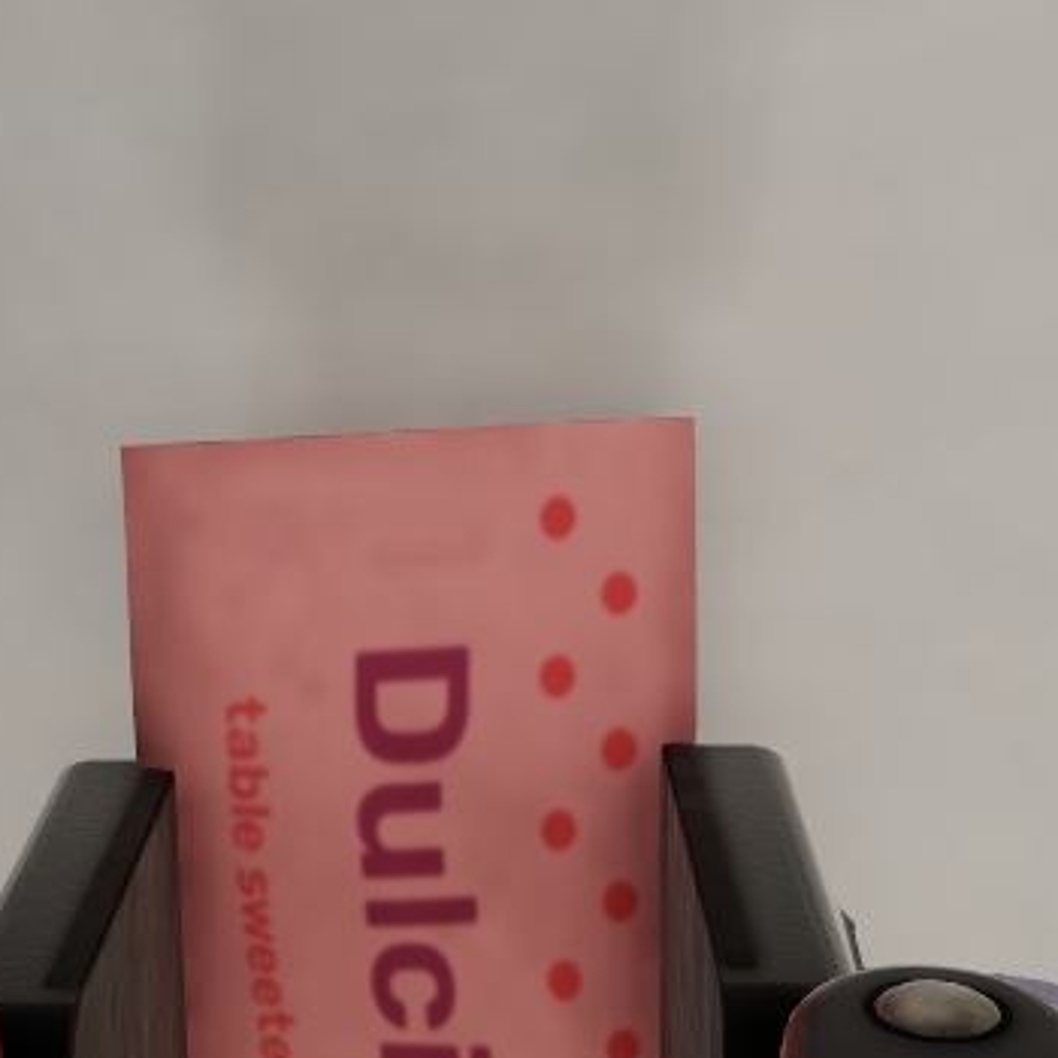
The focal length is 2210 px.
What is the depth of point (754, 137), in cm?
17.6
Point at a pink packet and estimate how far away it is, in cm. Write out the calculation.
Location: (391, 642)
Endpoints: (178, 817), (658, 808)
Apparent span = sqrt((658 - 178)^2 + (817 - 808)^2) = 480 px
Actual span: about 2.8 cm
Distance = focal length * actual span / apparent span = 2210 * 2.8 / 480 = 12.9 cm
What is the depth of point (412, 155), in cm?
17.8
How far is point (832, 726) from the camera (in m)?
0.181
